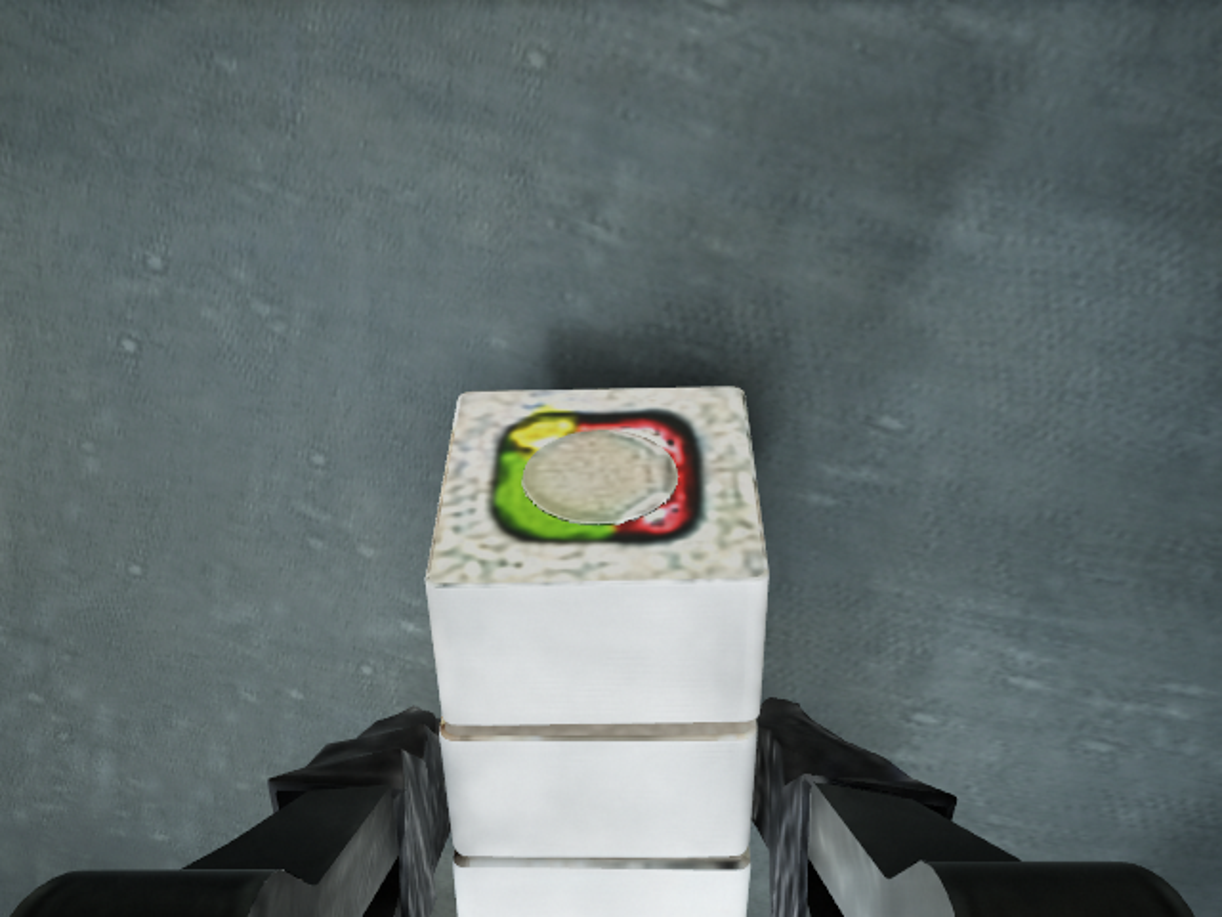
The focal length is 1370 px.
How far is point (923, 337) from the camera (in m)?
0.181
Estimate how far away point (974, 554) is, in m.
0.202
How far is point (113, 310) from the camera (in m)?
0.185
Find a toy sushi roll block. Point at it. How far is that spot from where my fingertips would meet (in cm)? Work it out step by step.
Where the fingertips would meet: at (603, 740), depth ≈ 18.2 cm
Toy sushi roll block: at (621, 597), depth ≈ 14.3 cm
Ahead = object depth - fingertip depth = 14.3 - 18.2 = -3.9 cm
Right of the fingertips ≈ 0.2 cm
Down from the fingertips ≈ -2.3 cm
Distance = √(ahead² + right² + down²) = √((-3.9)² + 0.2² + (-2.3)²) = 4.5 cm
